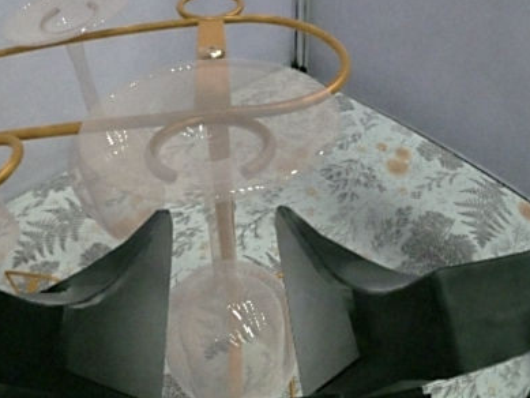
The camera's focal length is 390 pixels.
Input: Check whether the gold metal rack seen at (206, 38) sits less than 20 cm away from the jaw tips. Format: JSON
Output: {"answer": true}
Input: Check whether the point at (245, 255) sits less than 20 cm away from the jaw tips. Format: JSON
Output: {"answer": false}
Input: Check whether the point at (383, 255) sits less than 16 cm away from the jaw tips. Format: JSON
Output: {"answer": false}
